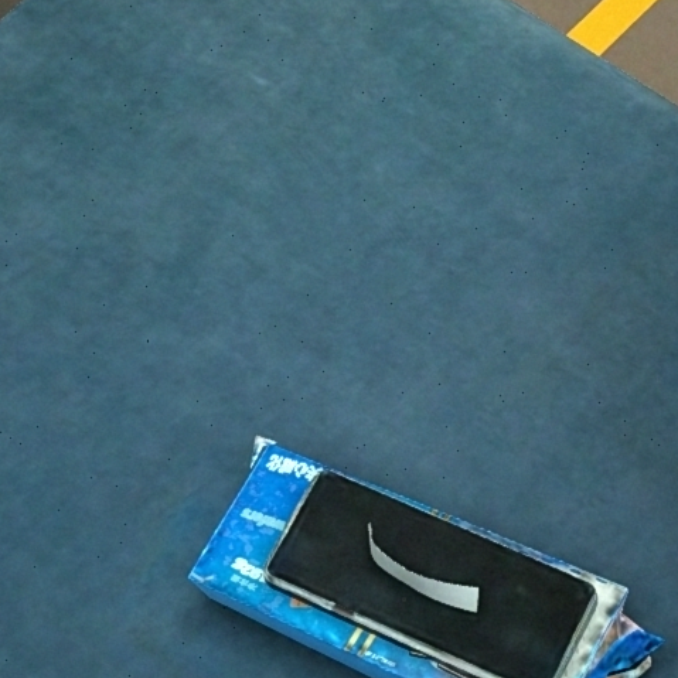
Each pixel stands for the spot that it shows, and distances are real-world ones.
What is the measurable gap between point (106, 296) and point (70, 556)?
17.2 cm

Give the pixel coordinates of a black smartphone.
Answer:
(538,609)

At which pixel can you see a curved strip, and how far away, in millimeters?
(443, 595), 1119 millimeters

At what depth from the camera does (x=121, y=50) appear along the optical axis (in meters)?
1.39

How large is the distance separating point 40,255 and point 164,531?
0.20 m

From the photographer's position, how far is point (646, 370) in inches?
49.50

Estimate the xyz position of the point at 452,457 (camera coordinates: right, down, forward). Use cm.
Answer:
(6.5, 6.8, 123.1)

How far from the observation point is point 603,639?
3.712ft

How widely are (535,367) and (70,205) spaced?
0.999ft

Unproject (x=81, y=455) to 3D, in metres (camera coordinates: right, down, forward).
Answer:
(-0.148, 0.067, 1.239)

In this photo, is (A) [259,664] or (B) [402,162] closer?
(A) [259,664]

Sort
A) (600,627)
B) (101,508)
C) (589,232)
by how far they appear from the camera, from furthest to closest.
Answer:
(589,232), (101,508), (600,627)

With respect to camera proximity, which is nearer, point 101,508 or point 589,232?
point 101,508

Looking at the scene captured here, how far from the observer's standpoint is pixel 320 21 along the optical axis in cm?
139.9

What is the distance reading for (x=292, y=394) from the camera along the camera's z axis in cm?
125.6

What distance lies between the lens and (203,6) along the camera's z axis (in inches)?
55.45

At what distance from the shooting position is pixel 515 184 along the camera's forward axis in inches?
52.28

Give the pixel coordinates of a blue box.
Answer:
[246, 555]

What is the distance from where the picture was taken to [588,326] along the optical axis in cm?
127.4

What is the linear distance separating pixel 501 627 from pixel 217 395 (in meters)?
0.24
